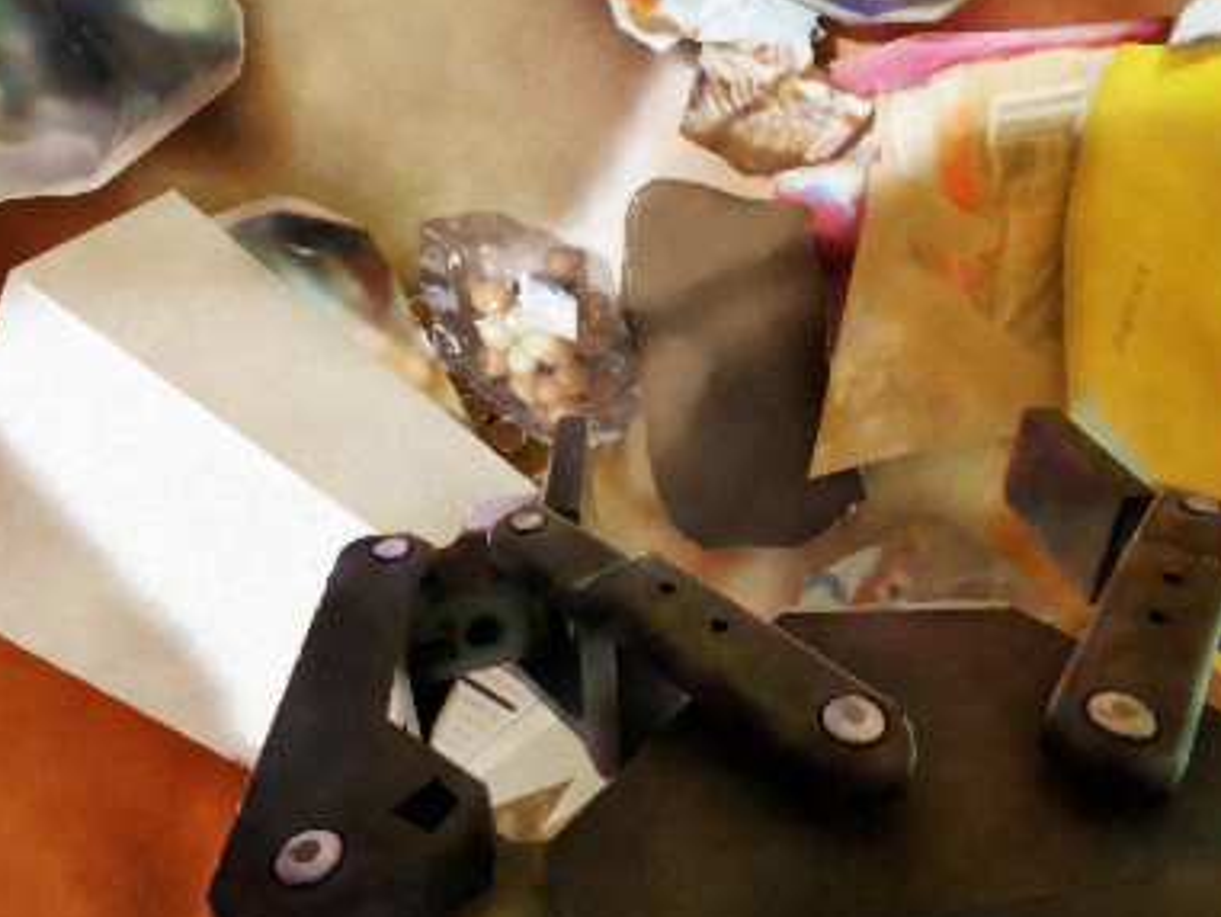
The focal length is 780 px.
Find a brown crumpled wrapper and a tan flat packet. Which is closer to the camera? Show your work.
Brown crumpled wrapper: pixel (748, 107), depth: about 19.2 cm
Tan flat packet: pixel (982, 360), depth: about 23.6 cm
Comparison: 19.2 < 23.6
Closer: brown crumpled wrapper
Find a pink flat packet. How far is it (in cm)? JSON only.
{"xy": [921, 56], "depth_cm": 20.7}
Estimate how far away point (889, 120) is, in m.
0.206
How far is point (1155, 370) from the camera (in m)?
0.187
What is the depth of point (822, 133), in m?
0.201
